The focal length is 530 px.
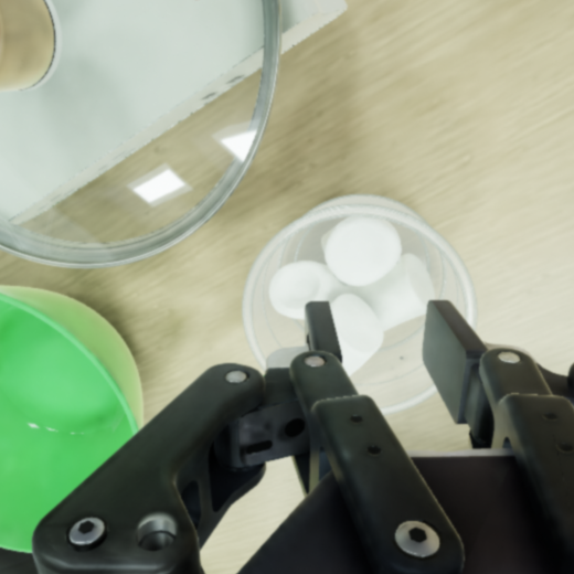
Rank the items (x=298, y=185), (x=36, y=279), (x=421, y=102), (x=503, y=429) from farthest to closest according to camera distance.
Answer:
(x=36, y=279) > (x=298, y=185) > (x=421, y=102) > (x=503, y=429)

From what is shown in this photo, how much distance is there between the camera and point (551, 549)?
7.2 cm

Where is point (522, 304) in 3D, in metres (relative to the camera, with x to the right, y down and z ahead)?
(0.115, 0.009, 0.262)

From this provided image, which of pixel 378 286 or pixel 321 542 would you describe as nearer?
pixel 321 542

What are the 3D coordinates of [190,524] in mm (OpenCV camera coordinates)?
(-15, 36, 79)

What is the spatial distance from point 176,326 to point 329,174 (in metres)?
0.119

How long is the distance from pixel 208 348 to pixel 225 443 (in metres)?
0.186

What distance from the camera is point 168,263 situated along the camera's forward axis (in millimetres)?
285

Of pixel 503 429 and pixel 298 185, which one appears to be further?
pixel 298 185

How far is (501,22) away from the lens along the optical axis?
0.223 m

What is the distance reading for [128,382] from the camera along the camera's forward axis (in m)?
0.256

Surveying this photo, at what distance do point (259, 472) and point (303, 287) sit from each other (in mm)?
130

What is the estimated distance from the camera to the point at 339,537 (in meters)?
0.077

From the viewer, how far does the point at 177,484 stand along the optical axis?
0.091 metres

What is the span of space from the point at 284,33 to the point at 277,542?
167 millimetres

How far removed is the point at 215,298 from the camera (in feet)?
0.944

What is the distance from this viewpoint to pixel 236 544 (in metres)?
0.352
